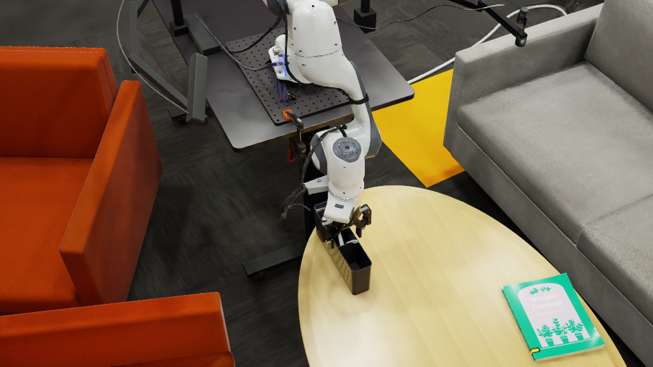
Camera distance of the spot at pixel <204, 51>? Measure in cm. About 235cm
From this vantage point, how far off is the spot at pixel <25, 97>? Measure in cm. About 232cm
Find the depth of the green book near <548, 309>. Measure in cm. About 188cm
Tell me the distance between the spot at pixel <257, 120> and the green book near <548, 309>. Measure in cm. About 98cm
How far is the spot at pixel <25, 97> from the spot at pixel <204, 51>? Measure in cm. About 60cm
